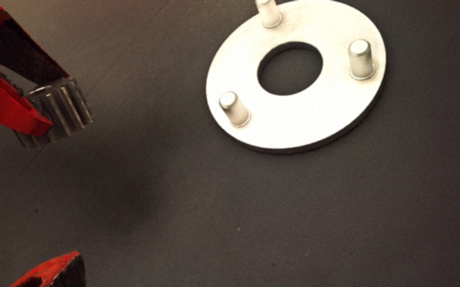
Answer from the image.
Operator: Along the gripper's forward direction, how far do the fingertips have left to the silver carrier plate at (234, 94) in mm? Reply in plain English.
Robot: The silver carrier plate: 195 millimeters.
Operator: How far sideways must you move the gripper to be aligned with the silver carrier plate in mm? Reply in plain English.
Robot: Close to 17 millimeters to the left.
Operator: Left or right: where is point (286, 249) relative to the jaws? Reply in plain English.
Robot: Right for point (286, 249).
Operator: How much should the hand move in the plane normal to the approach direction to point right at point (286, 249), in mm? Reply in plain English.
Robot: The sideways and vertical offset from the gripper's axis to point (286, 249) is 18 millimeters to the right and 84 millimeters down.
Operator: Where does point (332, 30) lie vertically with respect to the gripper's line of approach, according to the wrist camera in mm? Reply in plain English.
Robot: Estimate: 37 millimeters up.
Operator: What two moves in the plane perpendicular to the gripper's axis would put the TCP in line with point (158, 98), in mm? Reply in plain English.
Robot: The gripper should go 85 millimeters to the left and 23 millimeters down.
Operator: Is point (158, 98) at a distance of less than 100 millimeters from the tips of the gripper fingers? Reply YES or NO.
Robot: NO
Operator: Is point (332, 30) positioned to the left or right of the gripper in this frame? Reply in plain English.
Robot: Right, judging by the image.
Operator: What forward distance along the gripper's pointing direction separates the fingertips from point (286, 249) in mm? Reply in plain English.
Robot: Looks like 135 millimeters.
